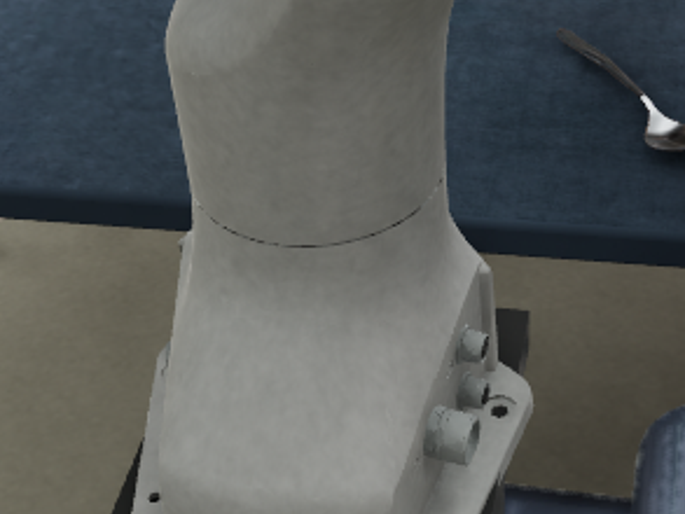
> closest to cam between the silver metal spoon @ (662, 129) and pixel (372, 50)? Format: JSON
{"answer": "pixel (372, 50)"}
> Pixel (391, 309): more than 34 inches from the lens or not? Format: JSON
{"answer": false}
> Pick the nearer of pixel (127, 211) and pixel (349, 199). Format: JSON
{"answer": "pixel (349, 199)"}
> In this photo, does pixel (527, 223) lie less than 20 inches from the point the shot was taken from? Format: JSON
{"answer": false}
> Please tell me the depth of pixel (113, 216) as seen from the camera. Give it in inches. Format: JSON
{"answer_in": 35.3}
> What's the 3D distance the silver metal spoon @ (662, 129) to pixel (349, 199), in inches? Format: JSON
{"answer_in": 14.4}
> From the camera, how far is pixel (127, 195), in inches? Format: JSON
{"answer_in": 34.9}
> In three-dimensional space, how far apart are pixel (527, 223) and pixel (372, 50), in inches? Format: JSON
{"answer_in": 12.8}
